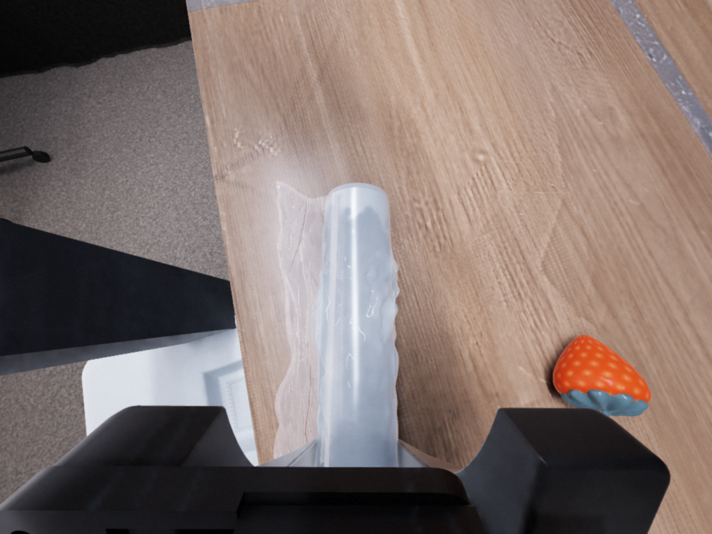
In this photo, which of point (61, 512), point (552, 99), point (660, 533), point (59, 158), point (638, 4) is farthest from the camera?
point (59, 158)

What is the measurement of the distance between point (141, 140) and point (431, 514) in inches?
70.93

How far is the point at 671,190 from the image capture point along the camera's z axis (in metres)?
0.218

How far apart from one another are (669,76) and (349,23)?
0.329m

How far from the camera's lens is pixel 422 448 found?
0.176 m

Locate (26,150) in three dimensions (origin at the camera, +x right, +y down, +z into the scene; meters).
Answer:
(-1.565, -0.554, 1.145)

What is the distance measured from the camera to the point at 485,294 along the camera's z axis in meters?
0.198

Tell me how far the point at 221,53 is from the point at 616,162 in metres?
0.395

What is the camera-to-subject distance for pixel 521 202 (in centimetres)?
21.4

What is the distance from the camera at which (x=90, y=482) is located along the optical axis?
31 mm

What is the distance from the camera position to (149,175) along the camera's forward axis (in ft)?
3.996

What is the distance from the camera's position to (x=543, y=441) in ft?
0.124

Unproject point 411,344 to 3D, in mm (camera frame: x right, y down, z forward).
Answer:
(44, 61, 190)

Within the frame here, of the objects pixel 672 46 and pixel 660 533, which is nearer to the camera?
pixel 660 533

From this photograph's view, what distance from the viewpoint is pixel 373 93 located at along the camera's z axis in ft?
0.770

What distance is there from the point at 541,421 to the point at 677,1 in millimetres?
498

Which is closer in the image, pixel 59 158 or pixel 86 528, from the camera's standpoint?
pixel 86 528
